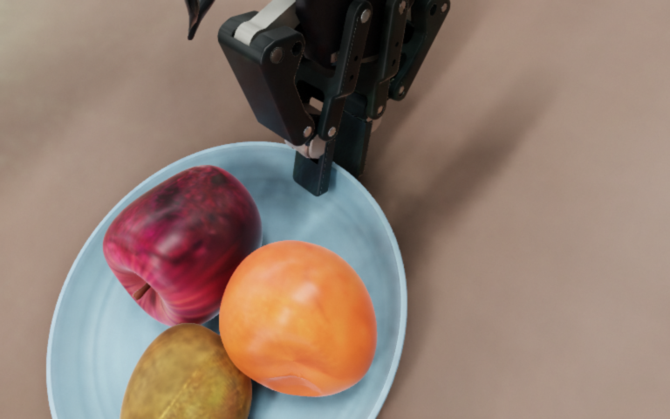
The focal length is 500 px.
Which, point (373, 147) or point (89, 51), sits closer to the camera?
point (373, 147)

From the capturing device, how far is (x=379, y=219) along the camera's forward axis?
10.03 inches

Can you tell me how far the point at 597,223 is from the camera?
0.26 m

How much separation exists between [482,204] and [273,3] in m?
0.15

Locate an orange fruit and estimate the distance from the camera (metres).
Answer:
[293,310], 0.202 metres

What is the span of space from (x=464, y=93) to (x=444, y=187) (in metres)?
0.07

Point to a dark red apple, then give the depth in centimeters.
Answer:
(169, 263), 22.1 centimeters

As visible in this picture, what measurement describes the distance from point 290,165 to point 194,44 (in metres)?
0.17

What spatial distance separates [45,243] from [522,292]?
308mm

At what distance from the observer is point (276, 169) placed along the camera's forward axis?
0.30 metres

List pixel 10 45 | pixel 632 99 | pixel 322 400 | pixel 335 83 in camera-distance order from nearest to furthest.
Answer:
pixel 335 83 < pixel 322 400 < pixel 632 99 < pixel 10 45

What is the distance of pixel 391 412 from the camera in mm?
241

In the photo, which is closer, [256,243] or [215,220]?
[215,220]

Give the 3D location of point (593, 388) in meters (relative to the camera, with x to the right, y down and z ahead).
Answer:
(0.116, 0.080, 0.224)

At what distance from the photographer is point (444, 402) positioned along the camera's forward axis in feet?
0.78

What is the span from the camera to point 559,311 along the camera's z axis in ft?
0.79

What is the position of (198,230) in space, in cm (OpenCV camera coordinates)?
(-6.3, 0.9, 23.0)

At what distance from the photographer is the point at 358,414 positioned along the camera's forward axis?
0.23m

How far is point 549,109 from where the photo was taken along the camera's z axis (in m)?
0.29
